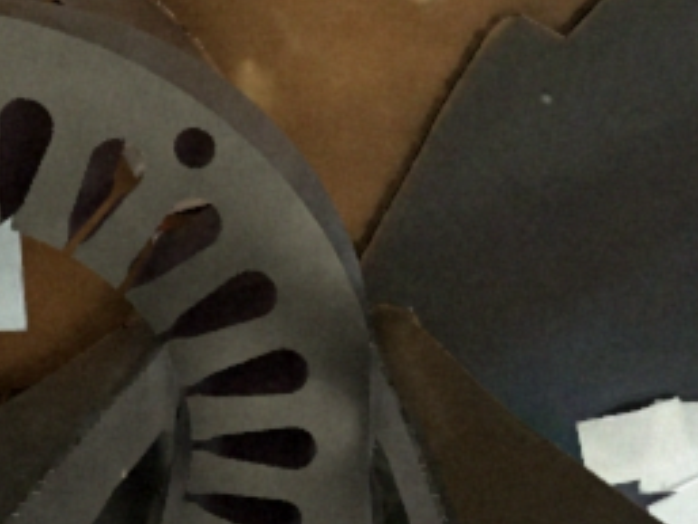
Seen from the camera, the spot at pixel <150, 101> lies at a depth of 6.6 cm.
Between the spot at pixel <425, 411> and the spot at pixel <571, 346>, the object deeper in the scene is the spot at pixel <571, 346>.
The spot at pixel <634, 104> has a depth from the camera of 18.4 cm.
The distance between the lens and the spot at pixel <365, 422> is 8.0 cm.
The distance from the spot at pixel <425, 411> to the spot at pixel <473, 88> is 13.0 cm.
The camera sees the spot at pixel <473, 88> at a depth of 17.4 cm.
